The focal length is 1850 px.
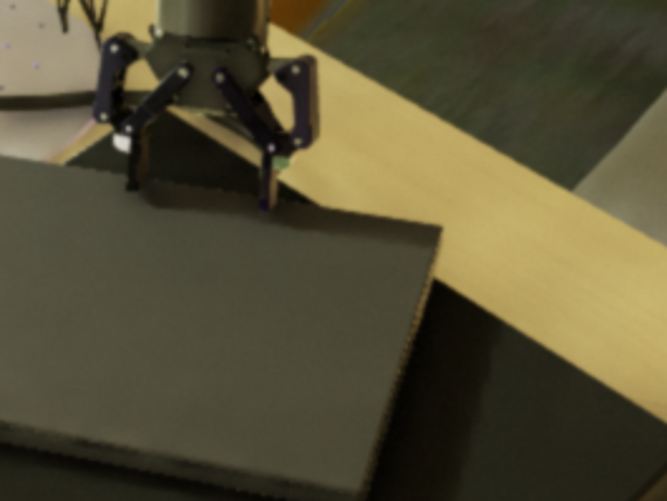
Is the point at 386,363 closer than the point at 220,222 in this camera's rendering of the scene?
Yes

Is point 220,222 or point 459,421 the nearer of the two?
point 459,421

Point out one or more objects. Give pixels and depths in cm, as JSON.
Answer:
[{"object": "laptop", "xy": [195, 275], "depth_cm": 120.1}]

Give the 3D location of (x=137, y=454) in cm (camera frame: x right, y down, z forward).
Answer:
(-11.8, 12.2, 110.7)

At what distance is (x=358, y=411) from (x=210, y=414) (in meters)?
0.090

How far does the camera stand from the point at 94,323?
1173mm

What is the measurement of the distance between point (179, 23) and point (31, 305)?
0.205 metres

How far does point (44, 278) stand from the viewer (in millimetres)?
1202

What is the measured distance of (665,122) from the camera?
2.121 m

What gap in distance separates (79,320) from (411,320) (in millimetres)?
211

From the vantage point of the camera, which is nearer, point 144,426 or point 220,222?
point 144,426

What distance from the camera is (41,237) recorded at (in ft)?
4.033

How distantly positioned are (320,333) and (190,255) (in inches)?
4.40

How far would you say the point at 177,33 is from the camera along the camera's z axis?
46.53 inches

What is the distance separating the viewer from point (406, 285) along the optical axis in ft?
3.907

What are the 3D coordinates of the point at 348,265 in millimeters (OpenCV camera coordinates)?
(10, 10, 1205)

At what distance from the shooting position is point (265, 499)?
1100 mm

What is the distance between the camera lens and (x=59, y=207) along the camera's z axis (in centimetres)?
125.0
